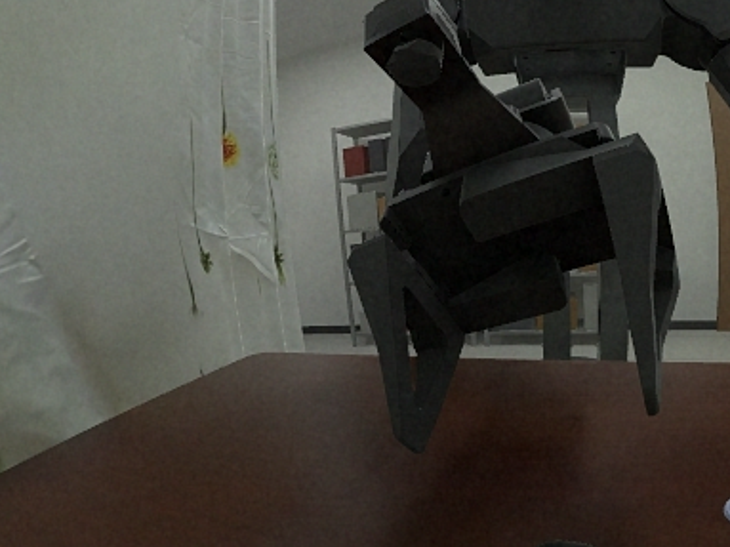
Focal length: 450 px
Of the spot at pixel (48, 44) and the spot at pixel (488, 178), which one is farther from the camera?
the spot at pixel (48, 44)

Depth estimate for the spot at pixel (624, 18), please. No need to be exact.
0.45 m

Could you estimate how far the spot at pixel (143, 159) is from the camera? No need to be exact.
0.52 m

Of the spot at pixel (25, 456) and the spot at pixel (555, 229), which lies nearer to the camera?
the spot at pixel (555, 229)

i need the depth for the spot at pixel (559, 20)
No need to be exact.
0.49 m

Not the pixel distance, the real one: how far is the spot at pixel (559, 20) from the spot at pixel (555, 229)? No need to be exact.
0.47 m

What's the straight distance from the spot at pixel (624, 18) over to the spot at pixel (143, 159)? No need to be exact.
0.63 m

